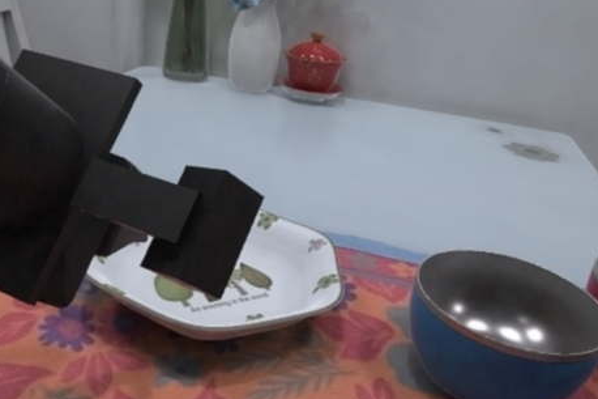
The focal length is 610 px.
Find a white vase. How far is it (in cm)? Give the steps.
Pixel: (256, 58)
Edges: (229, 42), (280, 42)
Size in pixels = 280 - 229 = 51 px
Real size ≈ 8.9 cm
Depth = focal length · real size / size in pixels = 610 · 8.9 / 51 = 106.5 cm
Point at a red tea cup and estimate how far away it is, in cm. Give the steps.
Pixel: (319, 76)
Edges: (287, 68), (337, 75)
Size in pixels = √((337 - 287)² + (75 - 68)²) = 50 px
Real size ≈ 8.8 cm
Depth = focal length · real size / size in pixels = 610 · 8.8 / 50 = 107.4 cm
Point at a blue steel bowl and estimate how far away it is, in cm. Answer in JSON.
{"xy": [505, 327], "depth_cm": 44.6}
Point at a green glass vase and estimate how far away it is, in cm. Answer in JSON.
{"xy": [184, 29], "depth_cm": 104.7}
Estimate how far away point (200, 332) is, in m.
0.38
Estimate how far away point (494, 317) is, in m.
0.45
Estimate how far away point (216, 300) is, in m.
0.45
